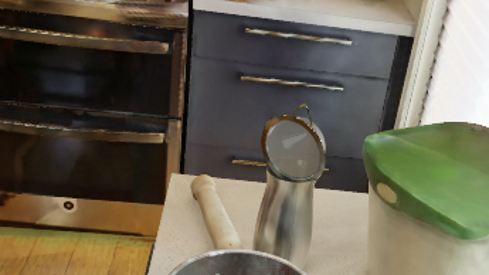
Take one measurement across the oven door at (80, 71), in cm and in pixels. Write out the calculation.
Physical size ≈ 29.0 cm
Edges: (77, 107), (85, 17)
Size in the image = √((85 − 77)² + (107 − 17)²) = 90 px
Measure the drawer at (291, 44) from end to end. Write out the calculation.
Physical size ≈ 64.5 cm
Edges: (192, 32), (394, 58)
Size in the image = √((394 − 192)² + (58 − 32)²) = 204 px
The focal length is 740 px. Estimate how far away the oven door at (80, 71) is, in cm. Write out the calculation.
Distance = focal length × physical size / size in the image = 740 × 29.0 / 90 = 238.4 cm
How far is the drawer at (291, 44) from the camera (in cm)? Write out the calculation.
Distance = focal length × physical size / size in the image = 740 × 64.5 / 204 = 234.0 cm
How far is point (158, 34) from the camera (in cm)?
221.0
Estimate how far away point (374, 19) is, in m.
2.31
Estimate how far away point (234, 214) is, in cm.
122.1
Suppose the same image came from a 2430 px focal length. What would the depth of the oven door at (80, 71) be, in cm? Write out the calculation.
Distance = focal length × physical size / size in the image = 2430 × 29.0 / 90 = 783.0 cm
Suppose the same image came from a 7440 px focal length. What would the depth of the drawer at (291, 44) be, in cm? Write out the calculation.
Distance = focal length × physical size / size in the image = 7440 × 64.5 / 204 = 2352.4 cm
